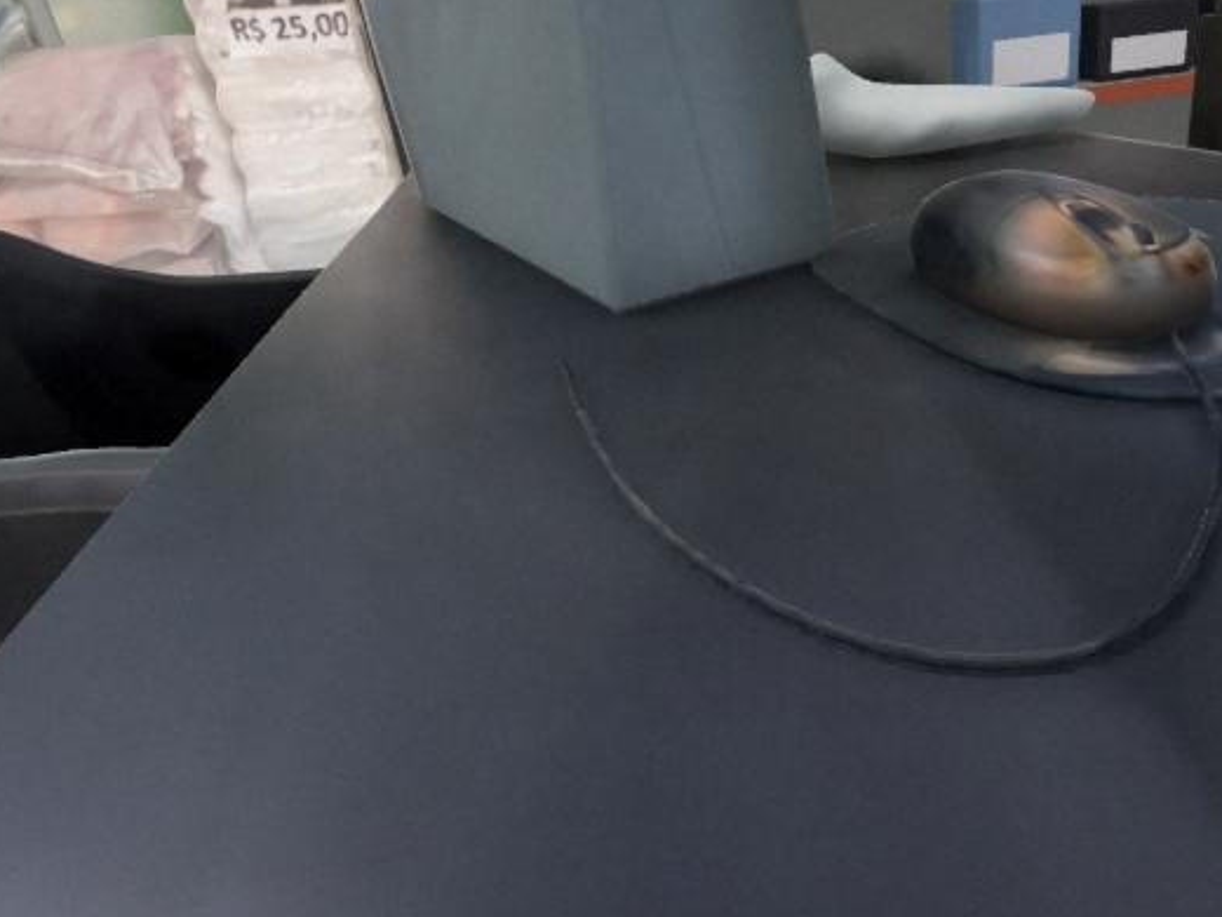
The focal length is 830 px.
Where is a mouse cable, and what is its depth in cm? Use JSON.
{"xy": [964, 661], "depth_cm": 11.8}
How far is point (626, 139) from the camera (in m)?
0.276
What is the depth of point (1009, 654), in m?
0.118
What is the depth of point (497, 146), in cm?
37.7
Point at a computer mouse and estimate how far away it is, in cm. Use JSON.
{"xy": [1117, 245], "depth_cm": 21.0}
